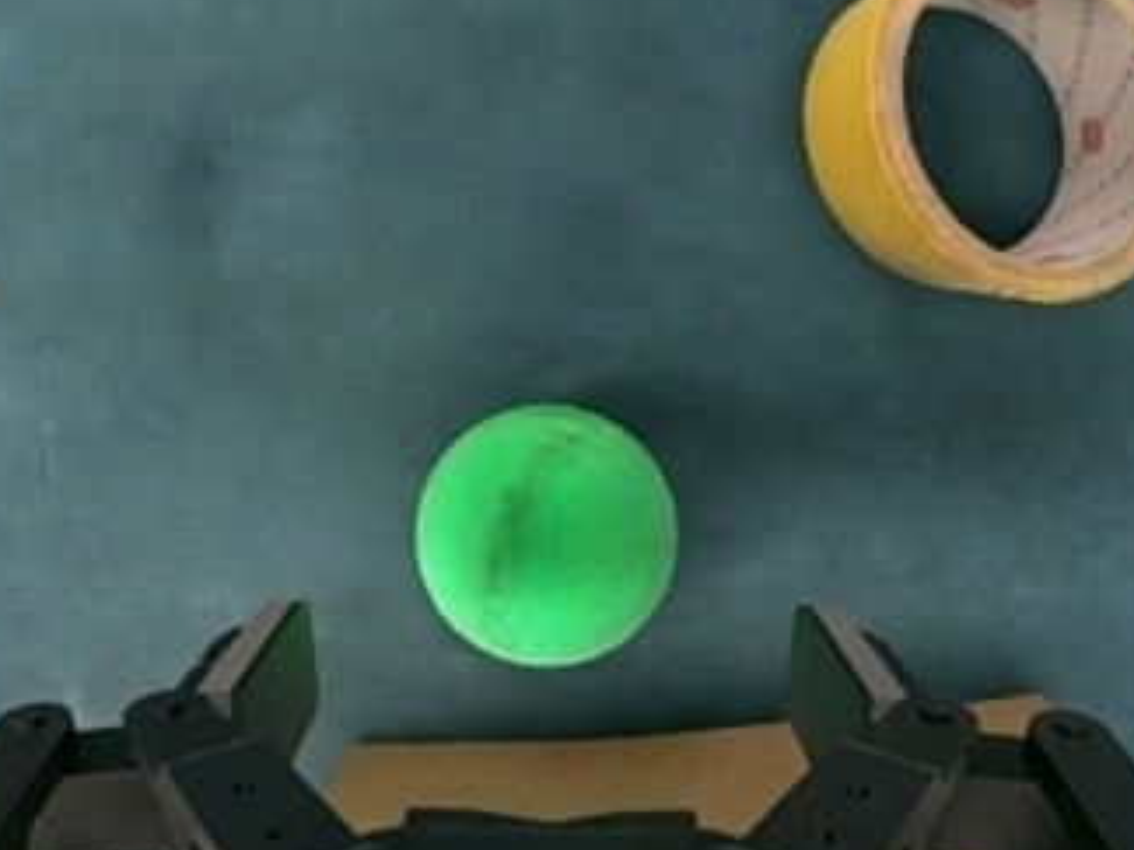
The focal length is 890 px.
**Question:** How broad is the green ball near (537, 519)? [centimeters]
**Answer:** 5.9

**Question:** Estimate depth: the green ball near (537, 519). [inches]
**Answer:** 7.3

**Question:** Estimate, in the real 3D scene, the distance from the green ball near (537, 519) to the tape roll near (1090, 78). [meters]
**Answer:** 0.191

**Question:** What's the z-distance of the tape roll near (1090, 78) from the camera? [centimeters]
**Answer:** 19.1

